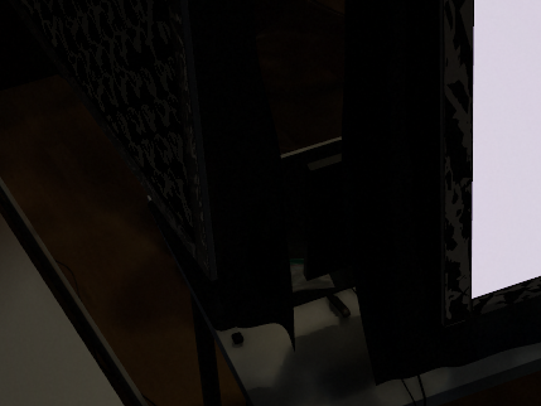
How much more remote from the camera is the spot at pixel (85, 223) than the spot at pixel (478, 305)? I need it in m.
1.65 m.
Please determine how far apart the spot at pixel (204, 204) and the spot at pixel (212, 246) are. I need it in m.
0.11 m.
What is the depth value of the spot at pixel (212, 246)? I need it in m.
4.02 m.
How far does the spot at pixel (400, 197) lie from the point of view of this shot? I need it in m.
3.92 m.
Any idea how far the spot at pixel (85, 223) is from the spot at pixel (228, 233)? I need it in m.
1.63 m.
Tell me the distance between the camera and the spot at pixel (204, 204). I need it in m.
3.94 m.
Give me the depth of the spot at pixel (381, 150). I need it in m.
3.82 m.
